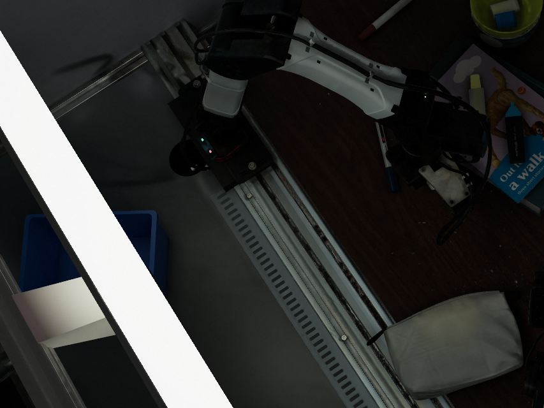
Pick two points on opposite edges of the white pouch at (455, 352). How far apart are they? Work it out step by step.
True size ≈ 12.9 cm
Opposite edges: (439, 303), (467, 386)
Size in the image = sqrt((467 - 439)^2 + (386 - 303)^2) = 88 px
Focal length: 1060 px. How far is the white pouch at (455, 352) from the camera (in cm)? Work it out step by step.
Distance = focal length * true size / size in the image = 1060 * 12.9 / 88 = 155.4 cm
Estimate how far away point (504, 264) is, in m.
1.629
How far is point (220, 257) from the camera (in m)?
1.689
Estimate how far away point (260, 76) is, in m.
1.778
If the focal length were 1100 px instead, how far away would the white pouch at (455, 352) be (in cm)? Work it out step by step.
Distance = focal length * true size / size in the image = 1100 * 12.9 / 88 = 161.2 cm
